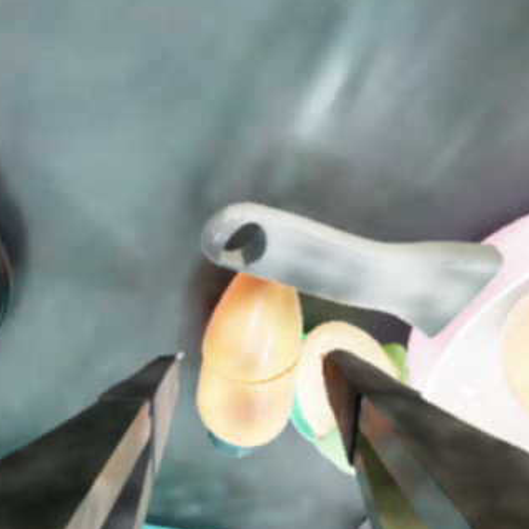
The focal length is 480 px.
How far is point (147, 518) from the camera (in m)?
0.25
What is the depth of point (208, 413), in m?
0.16
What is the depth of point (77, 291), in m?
0.15
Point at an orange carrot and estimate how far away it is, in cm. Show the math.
Position in the image: (268, 360)
Edge pixels: (203, 358), (295, 375)
Size in the image = sqrt((295 - 203)**2 + (375 - 358)**2) = 94 px
Actual size ~ 3.0 cm
Depth = focal length * actual size / size in the image = 480 * 3.0 / 94 = 15.3 cm
